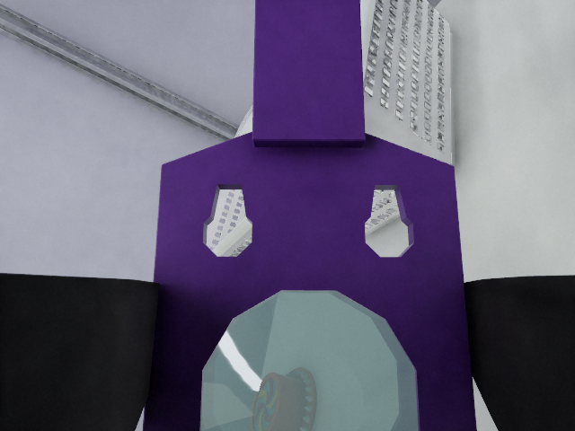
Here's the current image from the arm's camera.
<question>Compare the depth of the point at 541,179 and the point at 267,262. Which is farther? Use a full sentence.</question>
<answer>Of the two, the point at 541,179 and the point at 267,262, the farther is the point at 541,179.</answer>
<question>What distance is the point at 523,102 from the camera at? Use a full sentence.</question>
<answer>The distance from the camera to the point at 523,102 is 28.2 cm.</answer>
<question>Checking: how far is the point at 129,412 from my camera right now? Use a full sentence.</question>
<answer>From where the picture was taken, the point at 129,412 is about 7.3 cm away.</answer>
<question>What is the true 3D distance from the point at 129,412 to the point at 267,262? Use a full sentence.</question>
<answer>The point at 267,262 lies at a distance from the point at 129,412 of about 3.6 cm.</answer>
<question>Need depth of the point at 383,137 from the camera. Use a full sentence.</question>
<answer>Relative to the camera, the point at 383,137 sits at a depth of 27.8 cm.</answer>
